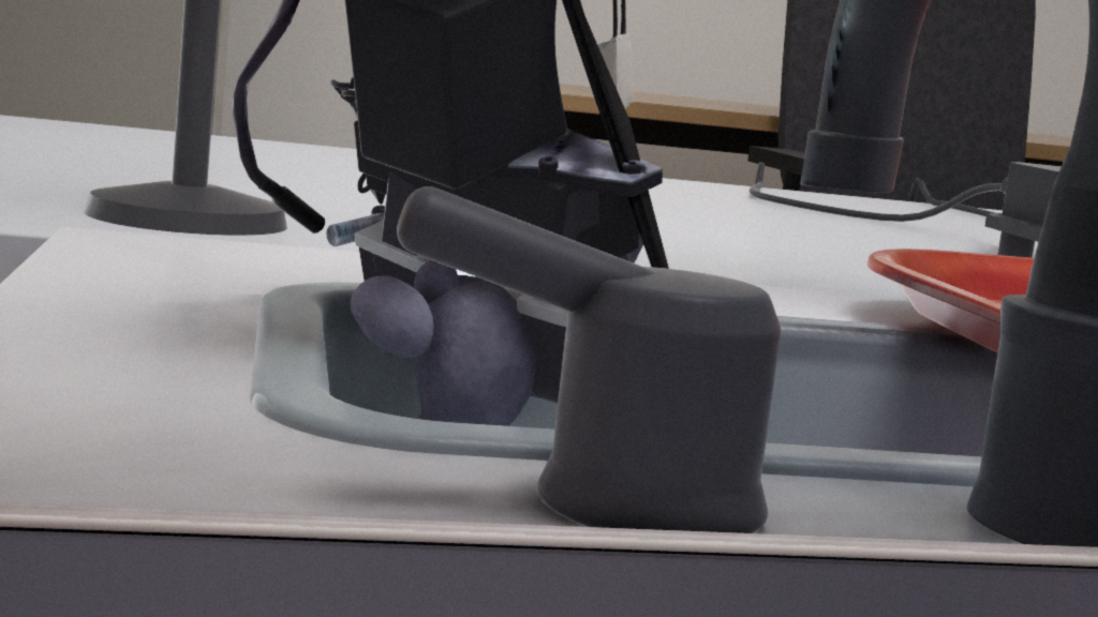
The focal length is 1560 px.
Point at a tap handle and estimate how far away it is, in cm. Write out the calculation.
Location: (682, 350)
Edges: (542, 500), (617, 257)
Apparent size = √((617 - 542)² + (500 - 257)²) = 254 px
Actual size ≈ 4.5 cm
Depth = focal length × actual size / apparent size = 1560 × 4.5 / 254 = 27.6 cm
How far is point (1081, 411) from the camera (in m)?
0.28
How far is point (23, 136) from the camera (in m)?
0.90
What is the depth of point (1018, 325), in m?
0.29
